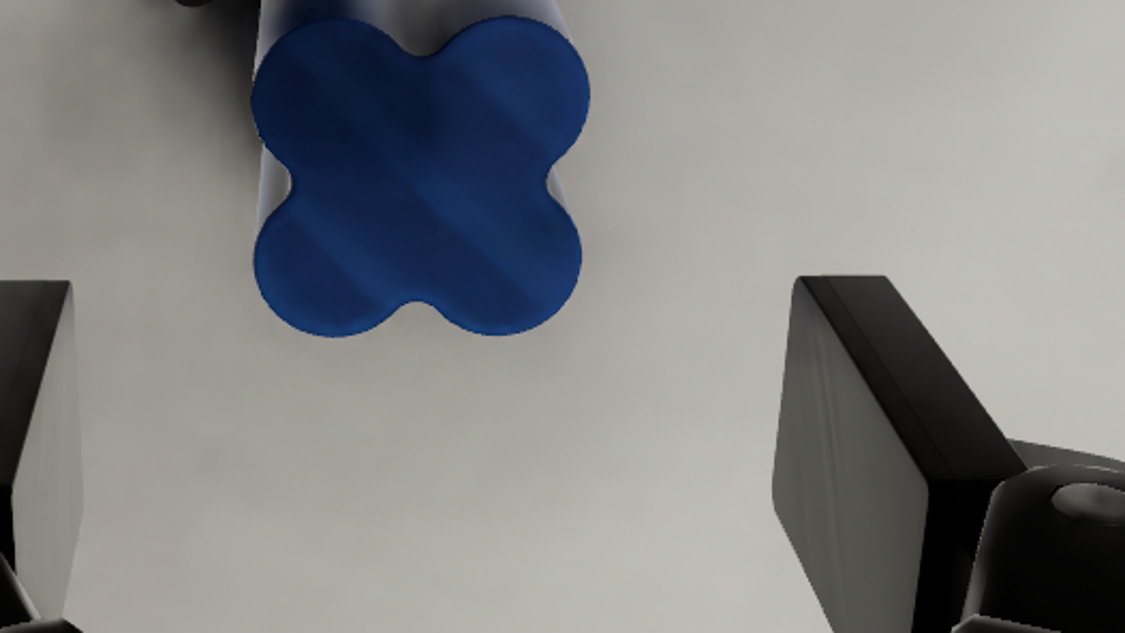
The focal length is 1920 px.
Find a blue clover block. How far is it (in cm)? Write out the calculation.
Location: (368, 67)
Edge pixels: (261, 137), (579, 133)
Apparent span = √((579 - 261)² + (137 - 133)²) = 318 px
Physical span ≈ 3.3 cm
Distance = focal length · physical span / apparent span = 1920 · 3.3 / 318 = 19.9 cm
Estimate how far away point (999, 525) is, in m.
0.111
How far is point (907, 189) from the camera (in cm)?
24.8
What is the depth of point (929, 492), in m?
0.121
